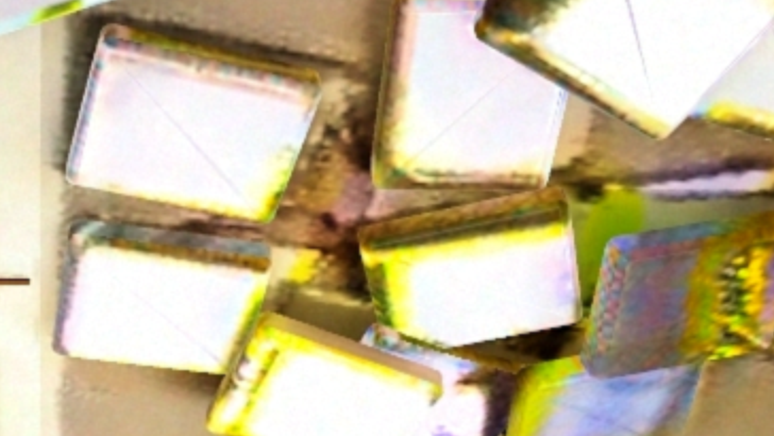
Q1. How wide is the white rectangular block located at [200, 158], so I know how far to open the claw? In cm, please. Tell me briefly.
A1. Just about 3.2 centimeters.

